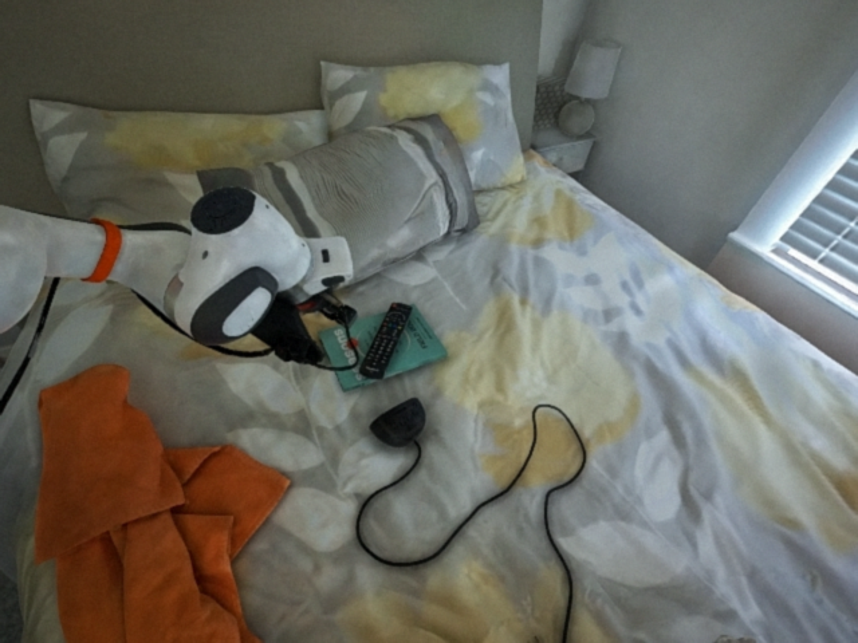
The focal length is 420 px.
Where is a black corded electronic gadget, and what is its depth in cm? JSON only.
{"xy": [405, 418], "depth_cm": 75.0}
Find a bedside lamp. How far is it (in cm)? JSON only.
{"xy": [595, 52], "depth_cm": 152.9}
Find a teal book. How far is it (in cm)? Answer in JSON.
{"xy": [408, 351], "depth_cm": 87.7}
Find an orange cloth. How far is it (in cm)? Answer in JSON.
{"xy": [134, 504], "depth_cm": 58.4}
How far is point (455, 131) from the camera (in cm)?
118.0
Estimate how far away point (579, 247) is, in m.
1.21
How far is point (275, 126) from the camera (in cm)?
104.8
